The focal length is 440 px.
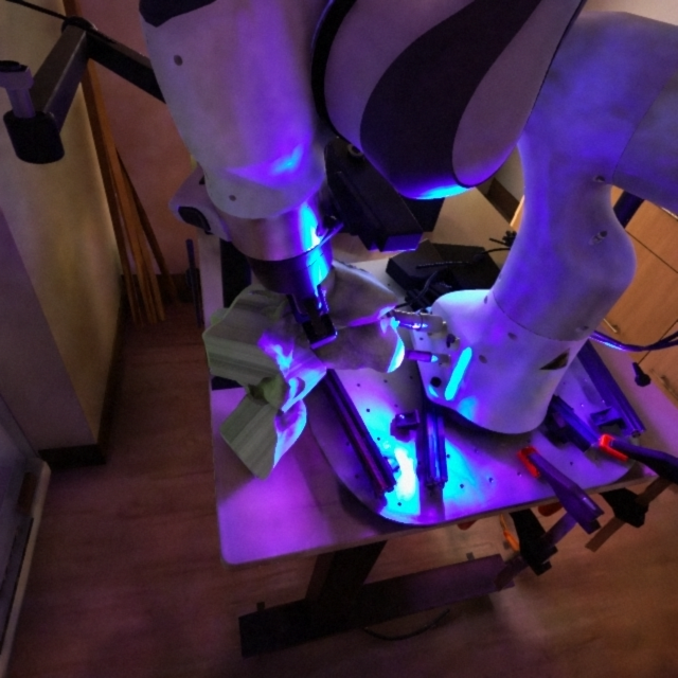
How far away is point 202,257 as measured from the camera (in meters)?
0.75

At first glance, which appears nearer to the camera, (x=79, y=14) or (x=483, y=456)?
(x=483, y=456)

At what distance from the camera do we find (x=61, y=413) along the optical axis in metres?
1.06

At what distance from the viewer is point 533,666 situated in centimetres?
104.7

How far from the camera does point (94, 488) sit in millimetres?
1186

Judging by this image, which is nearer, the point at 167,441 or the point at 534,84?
the point at 534,84

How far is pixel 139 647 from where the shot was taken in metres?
0.96

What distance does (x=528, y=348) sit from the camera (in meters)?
0.45

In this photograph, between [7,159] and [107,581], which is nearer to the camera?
[7,159]

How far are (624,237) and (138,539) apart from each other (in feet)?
3.94

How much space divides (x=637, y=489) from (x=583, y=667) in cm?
62.9

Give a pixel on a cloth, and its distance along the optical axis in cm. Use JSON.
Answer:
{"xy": [281, 377], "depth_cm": 42.8}

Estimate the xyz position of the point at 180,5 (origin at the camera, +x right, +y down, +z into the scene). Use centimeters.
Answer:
(-7.3, -15.3, 20.3)

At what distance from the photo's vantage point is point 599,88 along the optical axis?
321mm

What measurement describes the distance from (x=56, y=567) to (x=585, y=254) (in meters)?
1.26

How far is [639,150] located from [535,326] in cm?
17.1

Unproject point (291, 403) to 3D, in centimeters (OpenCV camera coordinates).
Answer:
(-5.0, 6.8, 47.0)

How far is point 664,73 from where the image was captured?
299 millimetres
